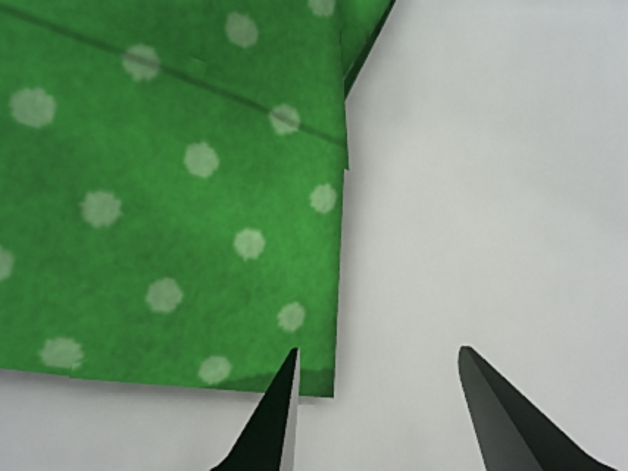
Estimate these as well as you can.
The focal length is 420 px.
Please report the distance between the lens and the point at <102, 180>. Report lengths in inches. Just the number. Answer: 4.0
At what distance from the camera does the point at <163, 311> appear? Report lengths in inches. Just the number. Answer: 4.3
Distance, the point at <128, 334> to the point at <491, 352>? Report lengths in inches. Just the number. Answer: 5.2
